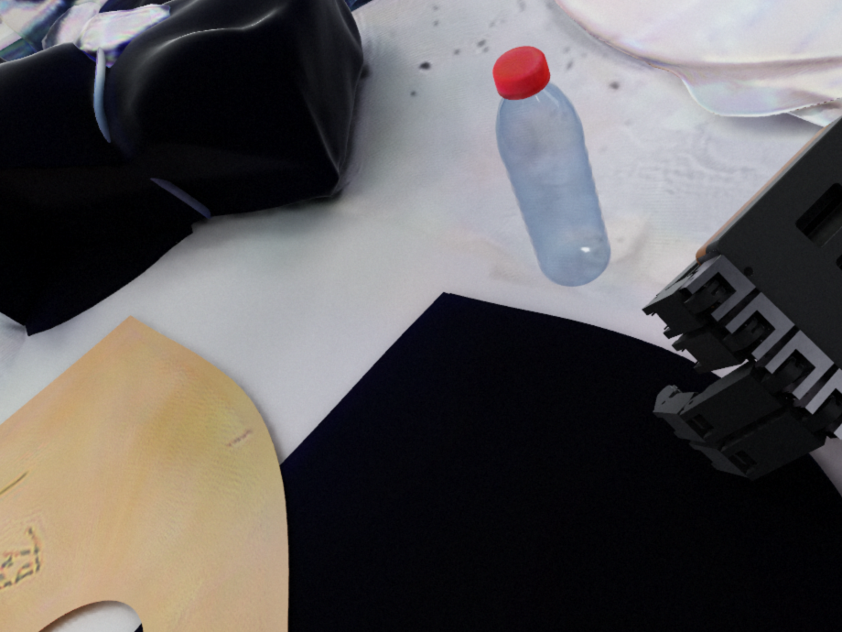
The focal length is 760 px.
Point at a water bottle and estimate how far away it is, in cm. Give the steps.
Pixel: (549, 169)
Endpoints: (515, 200), (593, 174)
Apparent size = √((593 − 515)² + (200 − 174)²) = 82 px
Real size ≈ 6.5 cm
Distance = focal length × real size / apparent size = 760 × 6.5 / 82 = 60.2 cm
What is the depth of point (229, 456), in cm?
69.2
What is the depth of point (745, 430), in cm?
45.1
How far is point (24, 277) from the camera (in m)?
0.95
